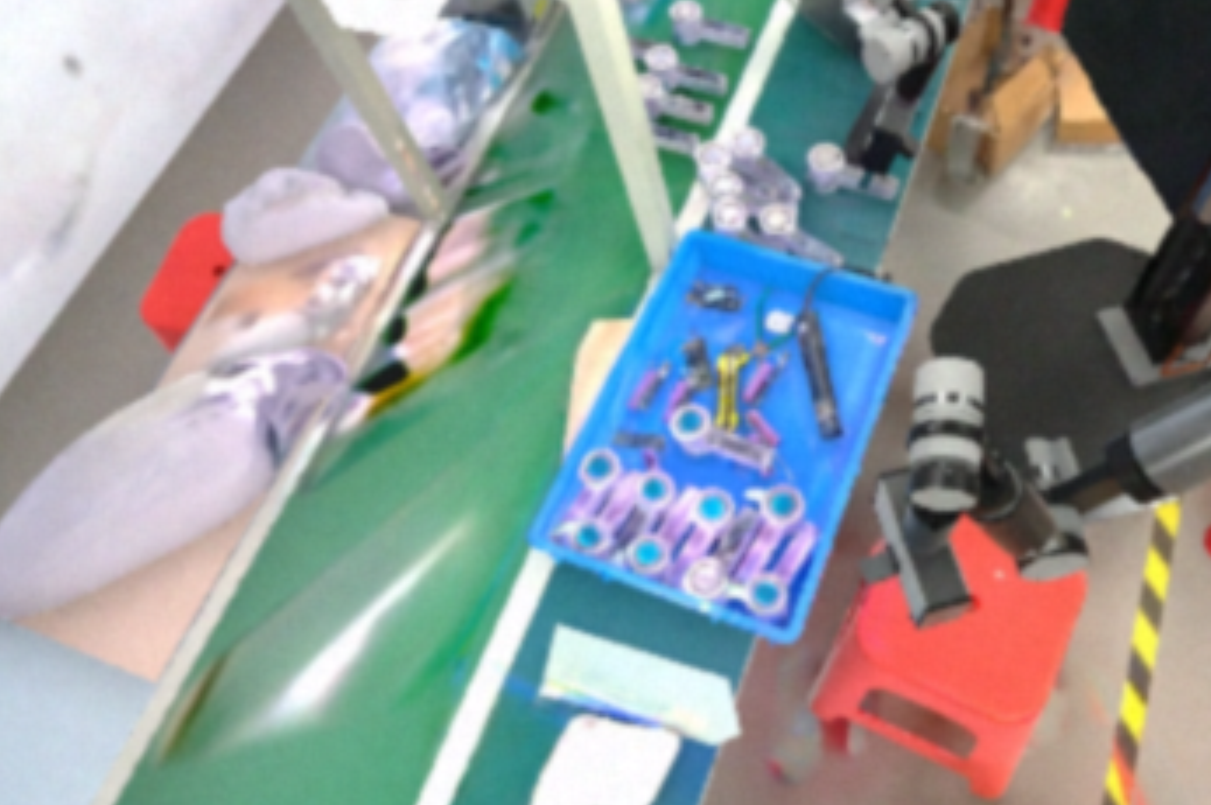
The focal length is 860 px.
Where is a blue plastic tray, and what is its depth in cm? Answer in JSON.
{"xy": [869, 323], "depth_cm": 130.2}
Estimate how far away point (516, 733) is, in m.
1.124
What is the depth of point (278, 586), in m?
1.263
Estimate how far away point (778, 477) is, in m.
1.217
